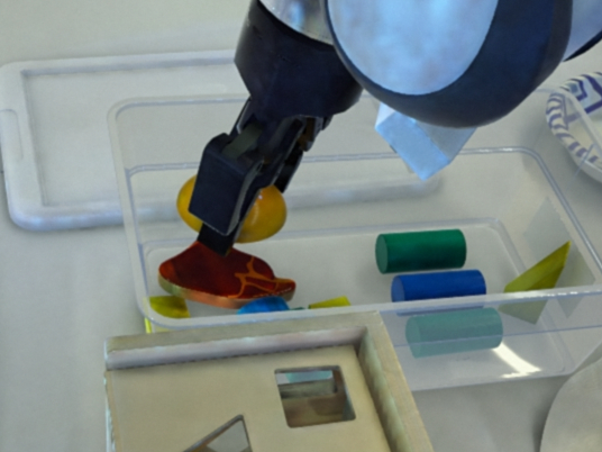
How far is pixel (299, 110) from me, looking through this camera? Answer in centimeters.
54.6
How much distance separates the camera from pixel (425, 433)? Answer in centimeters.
46.9
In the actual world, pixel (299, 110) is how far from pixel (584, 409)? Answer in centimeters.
28.0
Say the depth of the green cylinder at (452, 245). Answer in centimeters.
73.3
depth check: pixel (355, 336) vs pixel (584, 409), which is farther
pixel (584, 409)
